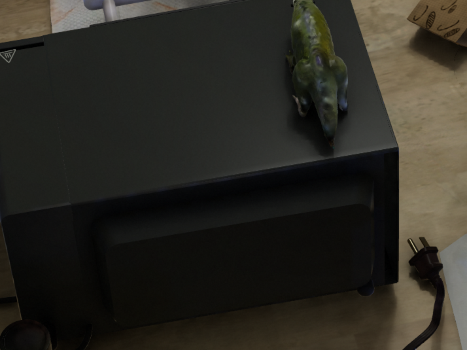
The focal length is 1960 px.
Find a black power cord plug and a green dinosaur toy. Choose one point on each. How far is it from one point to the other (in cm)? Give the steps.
Black power cord plug: pixel (422, 259), depth ≈ 183.8 cm
Green dinosaur toy: pixel (312, 66), depth ≈ 170.0 cm
Gap in the image plane ≈ 21.8 cm
Depth gap = 183.8 - 170.0 = 13.8 cm
Distance = sqrt(gap in the image plane^2 + depth gap^2) = sqrt(21.8^2 + 13.8^2) = 25.8 cm
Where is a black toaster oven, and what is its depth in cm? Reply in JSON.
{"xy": [82, 131], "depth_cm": 174.3}
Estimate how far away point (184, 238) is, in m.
1.695
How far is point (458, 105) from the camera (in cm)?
200.1
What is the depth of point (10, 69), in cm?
180.6
